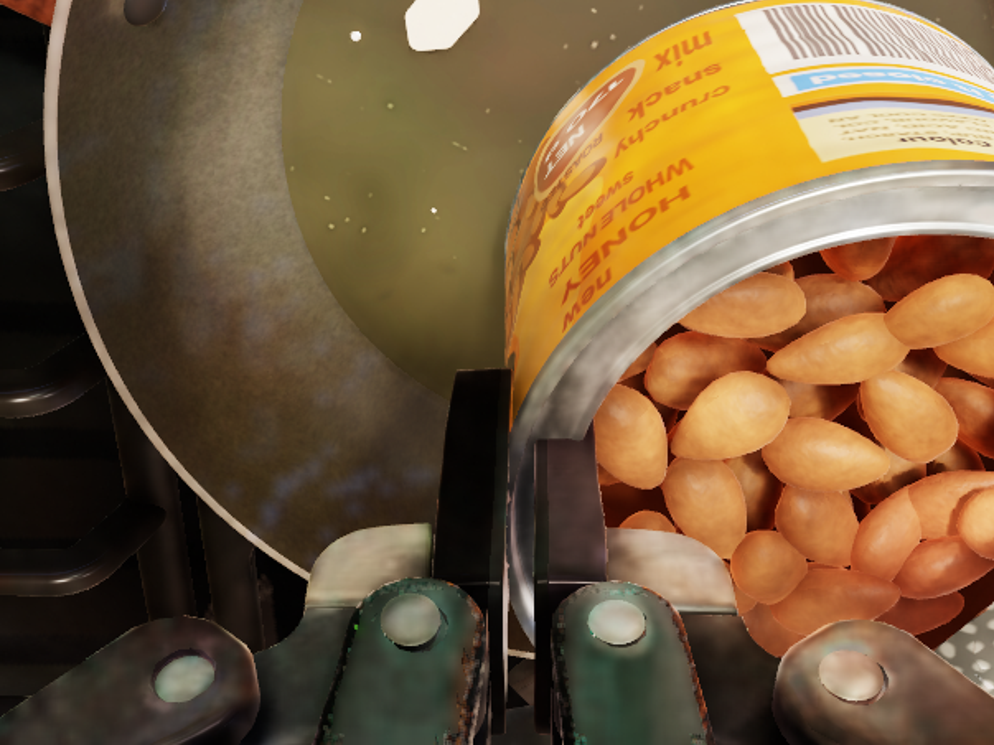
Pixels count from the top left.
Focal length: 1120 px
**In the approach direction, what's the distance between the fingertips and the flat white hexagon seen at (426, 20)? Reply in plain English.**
Moving straight along its axis, the tool tip reaches the level of the flat white hexagon seen at (426, 20) after 93 mm.

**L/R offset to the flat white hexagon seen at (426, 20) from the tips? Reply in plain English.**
Compared with the fingertips, the flat white hexagon seen at (426, 20) sits off to the side by 18 mm left.

